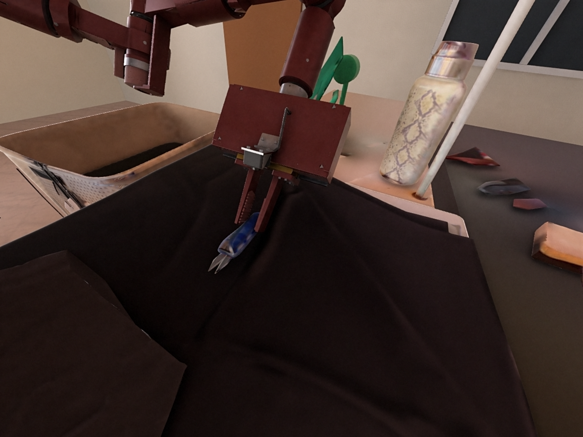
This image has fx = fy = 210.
Which object lies further away from the lens, the peach rectangular block at (x=569, y=254) or the dull red scrap at (x=522, y=205)?

The dull red scrap

Which object lies further away from the lens, the cream bottle at (x=428, y=116) or the dark red folded scrap at (x=469, y=156)?

The dark red folded scrap

Which object lies further away from the lens, the dark grey pointed scrap at (x=509, y=183) or the blue thread snips at (x=235, y=240)?

The dark grey pointed scrap

Which object lies further away from the lens, the spot at (x=162, y=221) or the spot at (x=581, y=180)?

The spot at (x=581, y=180)

Which object lies further away from the lens, the spot at (x=276, y=195) or the spot at (x=324, y=216)?

The spot at (x=324, y=216)

